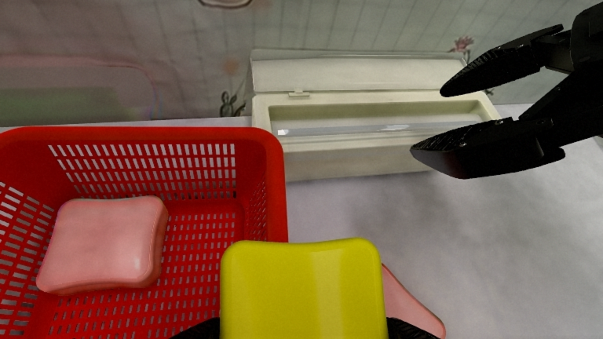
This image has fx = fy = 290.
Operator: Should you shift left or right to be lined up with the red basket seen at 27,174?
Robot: left
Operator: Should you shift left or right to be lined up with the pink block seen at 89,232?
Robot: left
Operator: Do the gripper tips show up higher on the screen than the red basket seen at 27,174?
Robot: no
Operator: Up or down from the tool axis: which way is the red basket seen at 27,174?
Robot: up
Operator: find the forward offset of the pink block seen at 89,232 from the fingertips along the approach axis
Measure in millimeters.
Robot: 103 millimeters
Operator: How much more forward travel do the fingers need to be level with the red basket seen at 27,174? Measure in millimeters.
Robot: 97 millimeters
